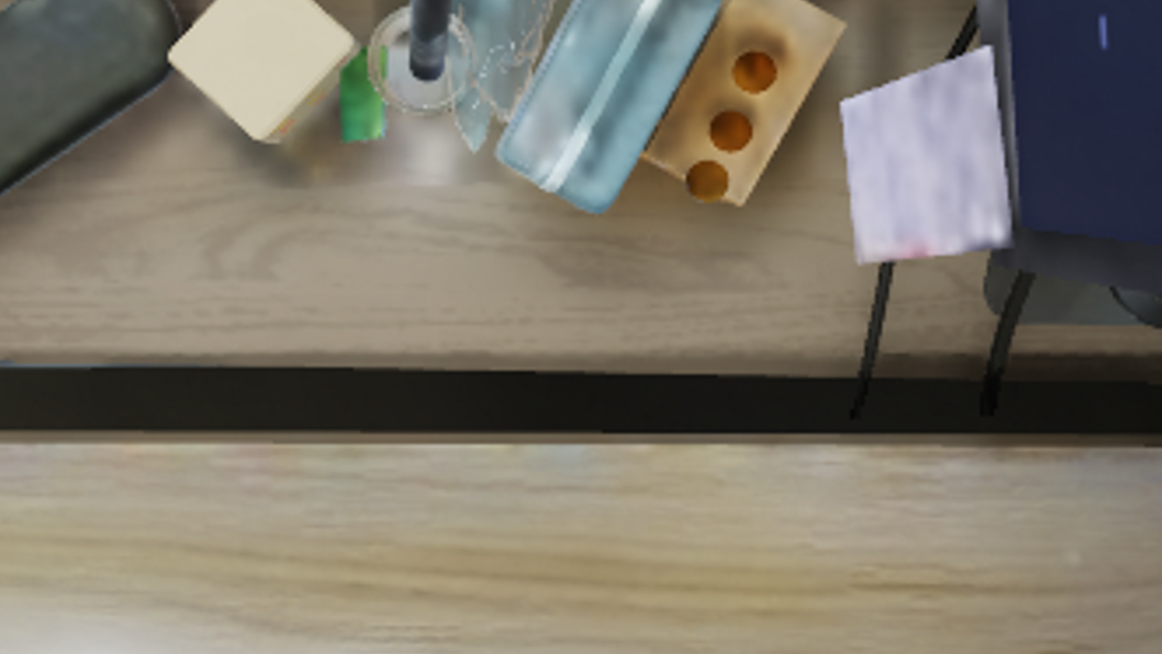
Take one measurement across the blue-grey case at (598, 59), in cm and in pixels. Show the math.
Physical size ≈ 5.2 cm
Edge pixels: (553, 35), (668, 97)
Size in pixels = √((668 − 553)² + (97 − 35)²) = 131 px
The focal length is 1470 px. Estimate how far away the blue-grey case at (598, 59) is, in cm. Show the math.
Depth = focal length × physical size ÷ size in pixels = 1470 × 5.2 ÷ 131 = 58.4 cm
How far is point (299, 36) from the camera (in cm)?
58.6
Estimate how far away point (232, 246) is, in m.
0.651
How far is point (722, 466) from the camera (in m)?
0.586
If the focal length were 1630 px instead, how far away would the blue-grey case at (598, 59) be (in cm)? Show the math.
Depth = focal length × physical size ÷ size in pixels = 1630 × 5.2 ÷ 131 = 64.7 cm
